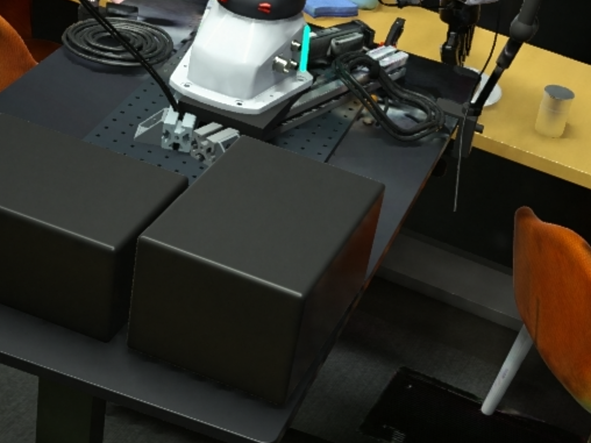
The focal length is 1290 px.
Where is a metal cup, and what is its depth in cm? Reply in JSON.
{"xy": [548, 120], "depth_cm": 236.3}
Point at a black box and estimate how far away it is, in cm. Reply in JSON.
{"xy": [286, 245], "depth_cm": 137.1}
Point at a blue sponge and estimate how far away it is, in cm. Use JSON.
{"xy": [322, 4], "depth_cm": 263.5}
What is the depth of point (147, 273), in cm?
135.0
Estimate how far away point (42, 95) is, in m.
1.839
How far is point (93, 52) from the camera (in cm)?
191.7
